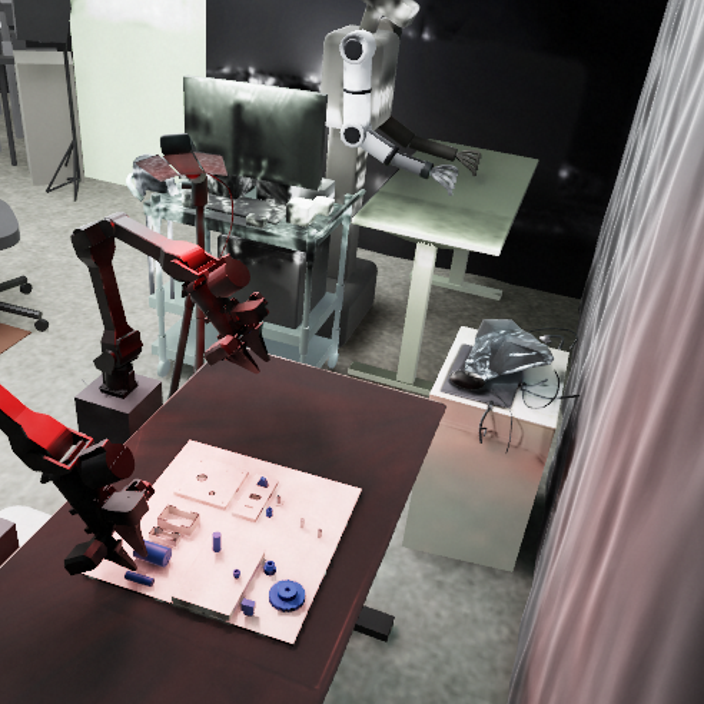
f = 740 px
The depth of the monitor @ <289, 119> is 2.53 m.
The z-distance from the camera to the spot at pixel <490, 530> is 2.29 m.
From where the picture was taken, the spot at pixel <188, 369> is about 3.14 m away.
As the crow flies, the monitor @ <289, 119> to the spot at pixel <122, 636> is 1.83 m.
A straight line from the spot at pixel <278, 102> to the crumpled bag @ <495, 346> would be 1.11 m long.
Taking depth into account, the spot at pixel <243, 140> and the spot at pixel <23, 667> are 1.93 m apart.
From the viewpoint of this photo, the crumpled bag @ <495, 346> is 2.23 m away.
